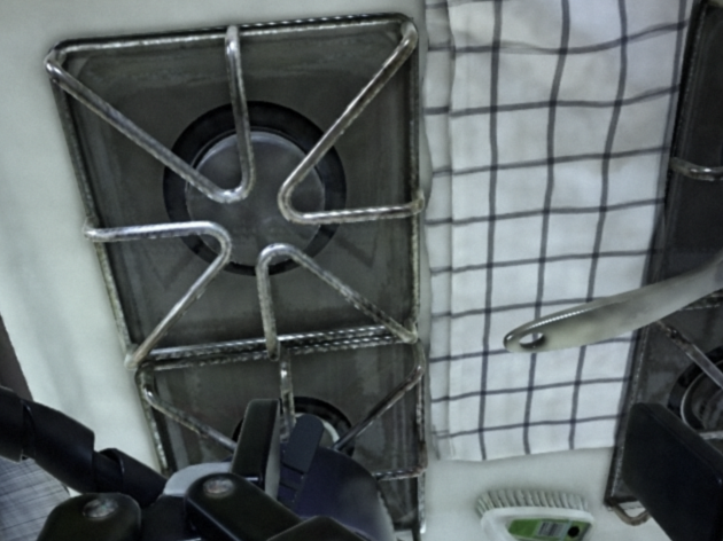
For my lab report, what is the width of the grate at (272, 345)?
I'd estimate 220mm.

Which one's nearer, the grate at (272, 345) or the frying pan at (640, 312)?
The frying pan is nearer.

